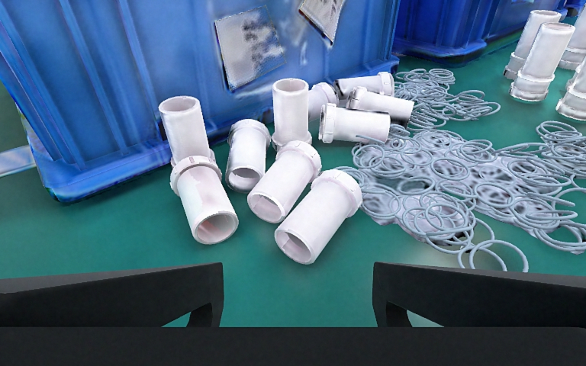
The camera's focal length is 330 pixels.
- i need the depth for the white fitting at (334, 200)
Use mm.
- About 171 mm
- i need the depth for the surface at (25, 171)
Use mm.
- About 237 mm
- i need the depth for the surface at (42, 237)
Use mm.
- About 188 mm
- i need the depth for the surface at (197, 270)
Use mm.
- About 76 mm
